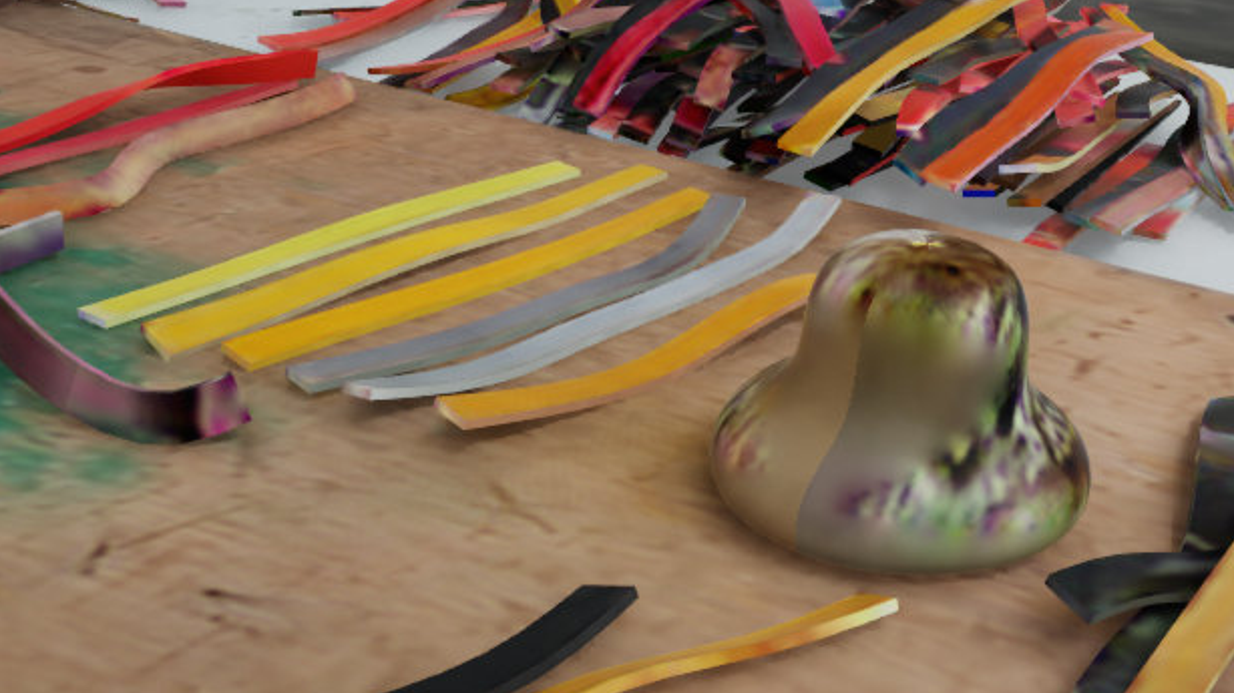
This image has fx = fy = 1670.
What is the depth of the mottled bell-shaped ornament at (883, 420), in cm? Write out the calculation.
Actual span ≈ 5.3 cm
Endpoints: (717, 486), (1026, 364)
Span in the image = √((1026 - 717)² + (486 - 364)²) = 332 px
Distance = focal length × actual span / span in the image = 1670 × 5.3 / 332 = 26.7 cm
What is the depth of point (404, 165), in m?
0.425
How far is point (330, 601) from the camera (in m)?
0.244
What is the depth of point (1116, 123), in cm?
48.0
